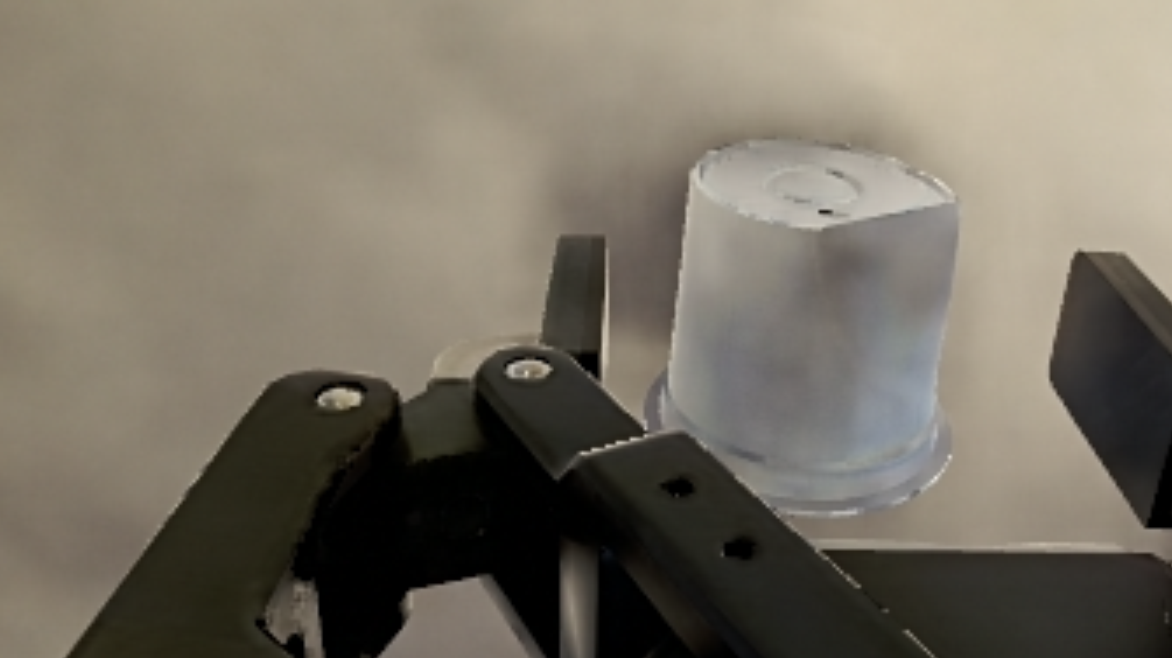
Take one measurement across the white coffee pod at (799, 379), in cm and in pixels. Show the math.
Actual span ≈ 5.9 cm
Opposite edges: (793, 514), (810, 140)
Span in pixels = √((810 − 793)² + (514 − 140)²) = 374 px
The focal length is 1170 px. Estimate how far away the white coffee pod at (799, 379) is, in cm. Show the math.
Distance = focal length × actual span / span in pixels = 1170 × 5.9 / 374 = 18.5 cm
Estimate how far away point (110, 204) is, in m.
0.196
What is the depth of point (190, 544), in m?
0.093
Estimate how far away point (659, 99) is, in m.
0.187
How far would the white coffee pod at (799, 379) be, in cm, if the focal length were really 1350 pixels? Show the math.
Distance = focal length × actual span / span in pixels = 1350 × 5.9 / 374 = 21.3 cm
